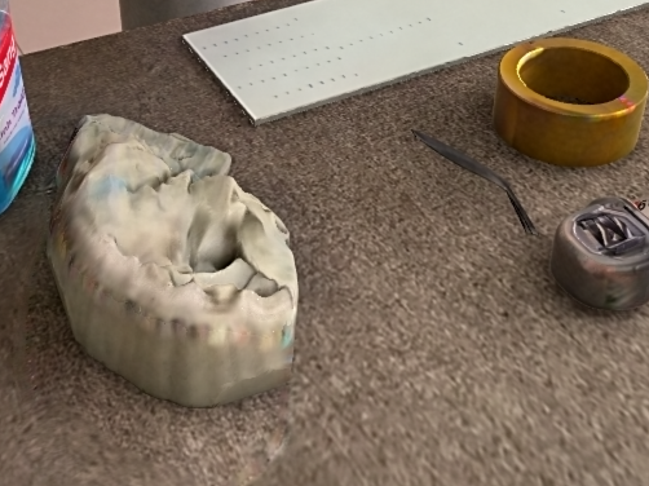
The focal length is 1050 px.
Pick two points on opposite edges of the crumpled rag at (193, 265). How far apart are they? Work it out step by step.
Actual span ≈ 15.7 cm
Opposite edges: (46, 250), (297, 277)
Apparent span = √((297 − 46)² + (277 − 250)²) = 252 px
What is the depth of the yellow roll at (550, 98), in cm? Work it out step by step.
Actual span ≈ 10.0 cm
Opposite edges: (496, 87), (642, 117)
Apparent span = √((642 − 496)² + (117 − 87)²) = 149 px
Distance = focal length × actual span ÷ apparent span = 1050 × 10.0 ÷ 149 = 70.5 cm
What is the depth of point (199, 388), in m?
0.564
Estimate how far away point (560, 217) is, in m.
0.690
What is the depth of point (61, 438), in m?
0.555
